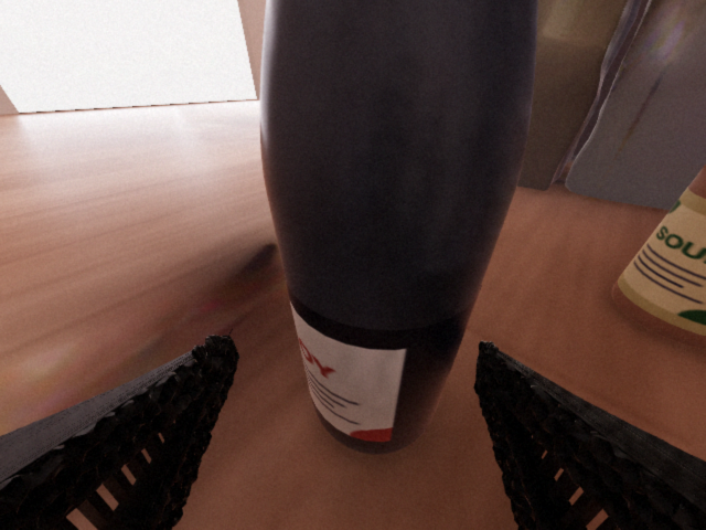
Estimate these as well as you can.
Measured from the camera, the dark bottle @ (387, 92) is 4 cm away.
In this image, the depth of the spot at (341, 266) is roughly 5 cm.
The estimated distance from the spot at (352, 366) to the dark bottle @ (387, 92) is 6 cm.
